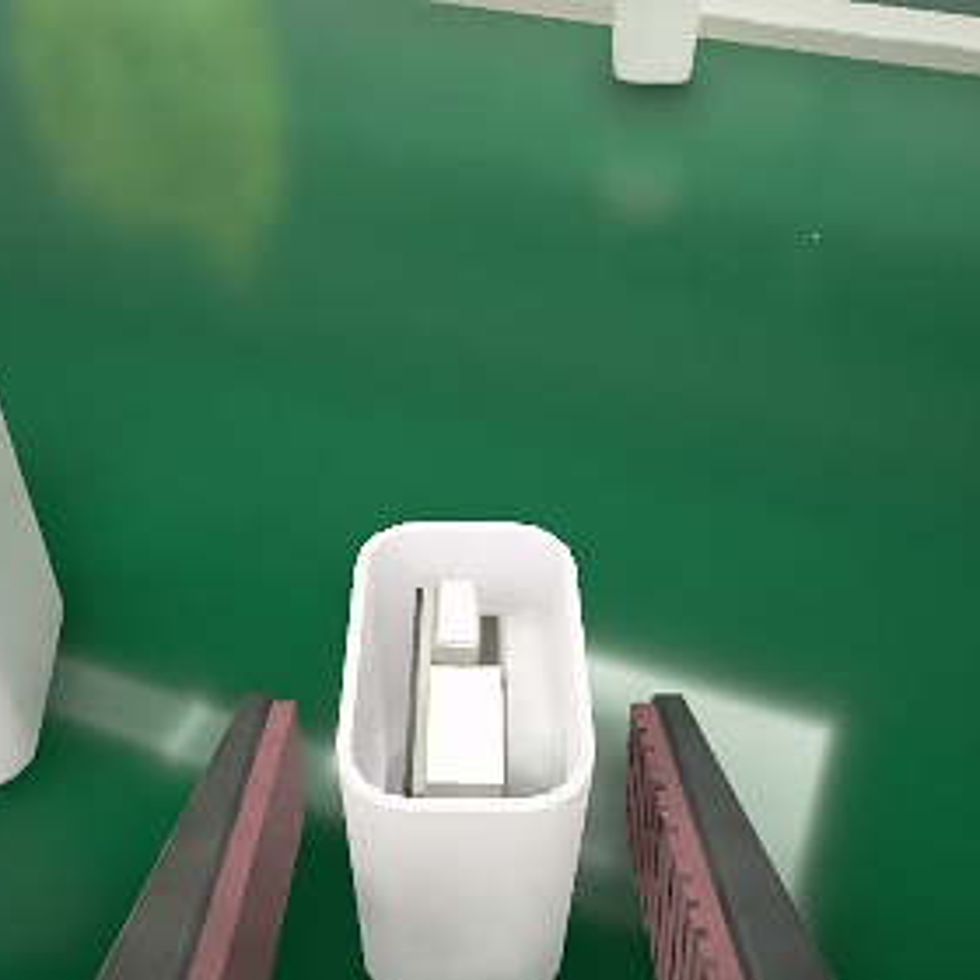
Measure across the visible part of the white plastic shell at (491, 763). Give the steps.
Real size ≈ 2.6 cm
Edges: (339, 763), (590, 763)
Size in pixels = 590 - 339 = 251 px
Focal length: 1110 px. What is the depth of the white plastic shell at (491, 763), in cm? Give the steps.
Distance = focal length * real size / size in pixels = 1110 * 2.6 / 251 = 11.5 cm
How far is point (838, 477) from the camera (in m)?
0.224
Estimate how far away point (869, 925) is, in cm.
15.2
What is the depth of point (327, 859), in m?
0.159
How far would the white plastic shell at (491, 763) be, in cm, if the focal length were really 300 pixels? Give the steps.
Distance = focal length * real size / size in pixels = 300 * 2.6 / 251 = 3.1 cm
